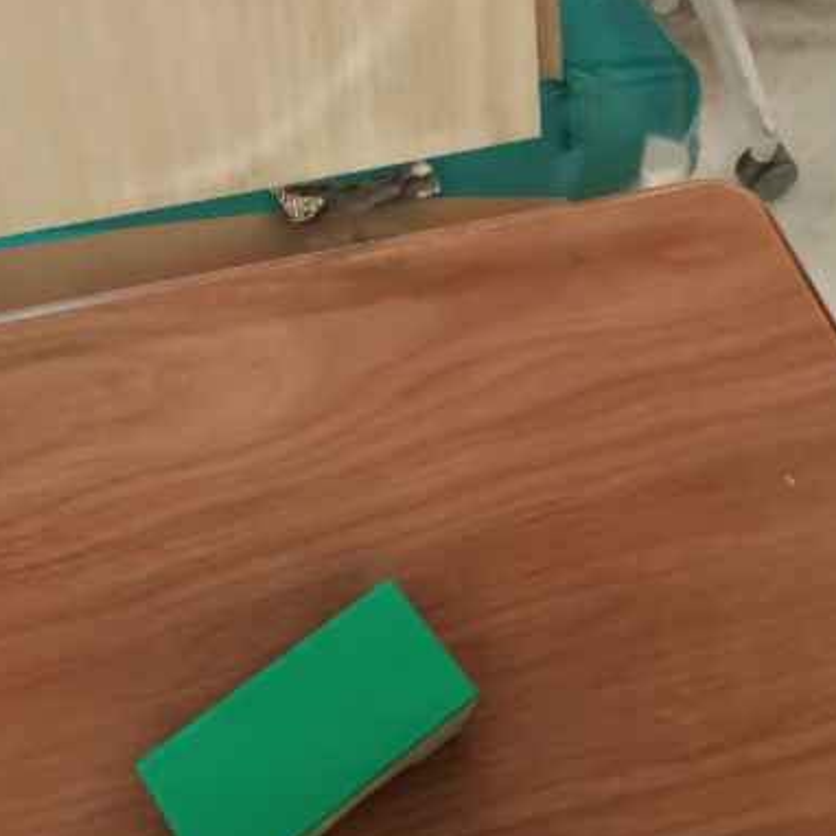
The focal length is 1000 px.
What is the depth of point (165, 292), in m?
0.28
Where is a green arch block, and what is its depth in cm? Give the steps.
Position in the image: (331, 694)
Edge pixels: (256, 675), (354, 806)
Span in the image = √((354 − 256)² + (806 − 675)²) = 164 px
Physical span ≈ 3.0 cm
Distance from the camera = focal length × physical span / span in the image = 1000 × 3.0 / 164 = 18.3 cm
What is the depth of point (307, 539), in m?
0.24
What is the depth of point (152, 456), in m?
0.25
